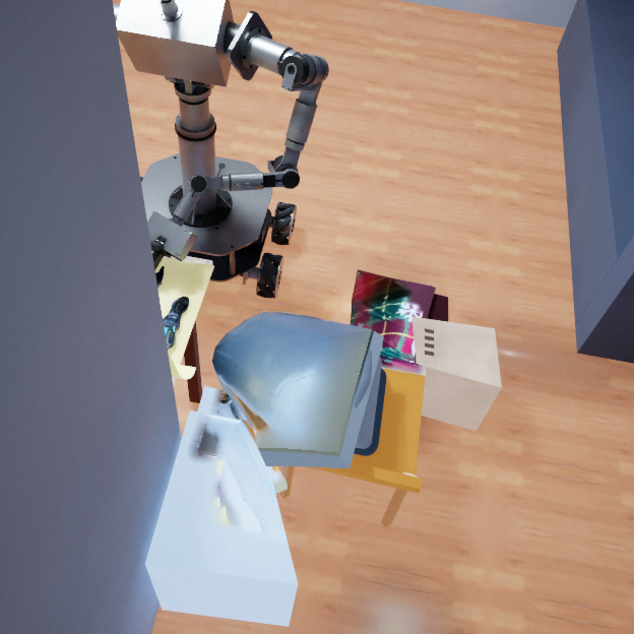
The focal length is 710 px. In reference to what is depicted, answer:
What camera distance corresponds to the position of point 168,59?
6.885 feet

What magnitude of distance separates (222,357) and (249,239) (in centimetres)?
75.8

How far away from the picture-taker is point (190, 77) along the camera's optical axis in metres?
2.193

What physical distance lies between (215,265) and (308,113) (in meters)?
0.933

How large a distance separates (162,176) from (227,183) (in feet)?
2.921

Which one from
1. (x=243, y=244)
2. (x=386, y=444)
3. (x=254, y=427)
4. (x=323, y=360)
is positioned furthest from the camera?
(x=243, y=244)

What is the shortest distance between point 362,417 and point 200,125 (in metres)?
1.179

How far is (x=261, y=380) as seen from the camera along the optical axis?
196.0cm

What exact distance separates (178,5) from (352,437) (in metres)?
1.288

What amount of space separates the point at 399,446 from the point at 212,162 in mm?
1230

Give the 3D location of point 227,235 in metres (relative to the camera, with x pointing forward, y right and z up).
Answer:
(2.729, -0.346, 0.315)

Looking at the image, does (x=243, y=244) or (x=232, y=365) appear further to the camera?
(x=243, y=244)

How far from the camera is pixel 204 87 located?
92.68 inches

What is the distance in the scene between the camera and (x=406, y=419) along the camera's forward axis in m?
2.245

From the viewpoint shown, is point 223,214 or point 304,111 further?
point 223,214

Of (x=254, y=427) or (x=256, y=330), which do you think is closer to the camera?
(x=254, y=427)

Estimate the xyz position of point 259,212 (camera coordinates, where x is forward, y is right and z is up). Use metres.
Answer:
(2.813, -0.228, 0.413)

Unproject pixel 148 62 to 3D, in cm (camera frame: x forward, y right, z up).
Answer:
(214.3, -50.8, 76.9)

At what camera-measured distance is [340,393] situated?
77.31 inches

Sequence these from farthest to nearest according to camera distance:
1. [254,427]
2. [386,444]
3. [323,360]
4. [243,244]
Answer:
[243,244] → [386,444] → [323,360] → [254,427]

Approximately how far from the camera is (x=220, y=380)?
2060 mm

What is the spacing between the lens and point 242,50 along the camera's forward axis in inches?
79.58

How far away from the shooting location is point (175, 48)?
2021 mm
